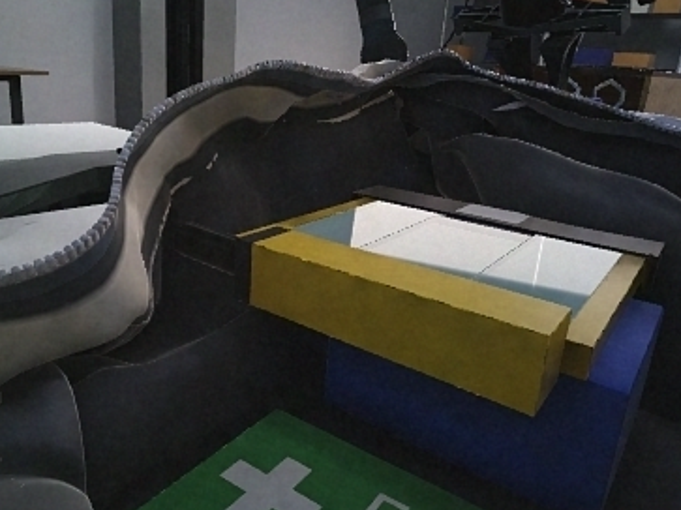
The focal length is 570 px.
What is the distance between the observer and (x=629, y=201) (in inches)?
10.91

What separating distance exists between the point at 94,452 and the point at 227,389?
53mm

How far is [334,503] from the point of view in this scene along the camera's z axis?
0.141 metres

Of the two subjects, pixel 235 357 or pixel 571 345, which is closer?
pixel 571 345

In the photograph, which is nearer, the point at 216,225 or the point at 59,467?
the point at 59,467

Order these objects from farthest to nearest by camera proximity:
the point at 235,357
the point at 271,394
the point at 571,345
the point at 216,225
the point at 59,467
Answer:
the point at 216,225 → the point at 271,394 → the point at 235,357 → the point at 571,345 → the point at 59,467

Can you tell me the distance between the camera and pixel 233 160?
294mm

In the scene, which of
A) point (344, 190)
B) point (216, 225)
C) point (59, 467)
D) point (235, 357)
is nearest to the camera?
point (59, 467)

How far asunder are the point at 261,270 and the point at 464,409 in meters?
0.080

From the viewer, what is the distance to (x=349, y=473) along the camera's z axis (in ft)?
0.497

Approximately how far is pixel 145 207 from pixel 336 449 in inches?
4.67

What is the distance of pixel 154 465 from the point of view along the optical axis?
6.90 inches

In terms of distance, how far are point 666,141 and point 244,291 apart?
22.5 centimetres

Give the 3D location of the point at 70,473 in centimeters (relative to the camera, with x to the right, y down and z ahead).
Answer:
(-6.7, 5.4, 13.8)

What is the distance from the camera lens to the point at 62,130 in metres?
1.006

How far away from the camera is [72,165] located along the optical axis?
543 mm

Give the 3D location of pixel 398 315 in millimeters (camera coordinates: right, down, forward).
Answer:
(16, 17, 167)

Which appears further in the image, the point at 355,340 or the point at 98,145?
the point at 98,145

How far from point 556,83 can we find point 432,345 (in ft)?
1.614

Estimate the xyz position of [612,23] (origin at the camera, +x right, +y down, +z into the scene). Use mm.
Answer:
(233, -201, 506)

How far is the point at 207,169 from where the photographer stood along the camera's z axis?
0.850 feet

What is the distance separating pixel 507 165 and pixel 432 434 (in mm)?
163

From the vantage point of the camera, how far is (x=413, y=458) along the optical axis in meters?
0.199
